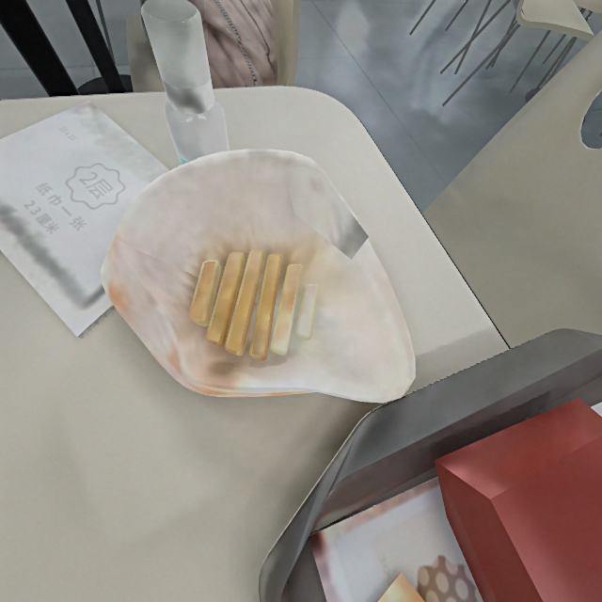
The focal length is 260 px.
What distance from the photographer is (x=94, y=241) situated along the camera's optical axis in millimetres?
178

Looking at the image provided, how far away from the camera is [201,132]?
15.6 cm

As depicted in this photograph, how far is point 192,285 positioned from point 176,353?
0.036 metres

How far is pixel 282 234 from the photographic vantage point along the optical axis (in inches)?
5.64

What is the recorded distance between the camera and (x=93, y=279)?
0.167 m

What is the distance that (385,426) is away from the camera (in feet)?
0.446

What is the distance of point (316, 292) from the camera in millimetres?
139

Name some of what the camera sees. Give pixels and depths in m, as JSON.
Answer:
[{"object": "fry", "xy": [303, 319], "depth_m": 0.134}, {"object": "small container", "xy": [202, 111], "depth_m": 0.151}, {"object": "printed tray liner", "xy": [409, 532], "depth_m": 0.133}]

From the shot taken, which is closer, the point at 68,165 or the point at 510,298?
the point at 68,165

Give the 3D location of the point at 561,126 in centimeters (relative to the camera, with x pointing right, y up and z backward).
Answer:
(30.9, 20.7, -30.7)

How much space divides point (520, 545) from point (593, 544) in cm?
3.7

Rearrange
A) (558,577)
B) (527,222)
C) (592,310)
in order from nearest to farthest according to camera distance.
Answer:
(558,577)
(592,310)
(527,222)

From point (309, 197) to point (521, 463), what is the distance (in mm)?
164

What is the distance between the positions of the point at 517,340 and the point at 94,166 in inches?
23.48

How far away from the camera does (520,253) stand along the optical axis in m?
0.390

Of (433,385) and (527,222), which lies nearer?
(433,385)

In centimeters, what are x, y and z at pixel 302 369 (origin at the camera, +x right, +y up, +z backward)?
(0.1, -3.1, -11.9)

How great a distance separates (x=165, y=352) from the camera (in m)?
0.133
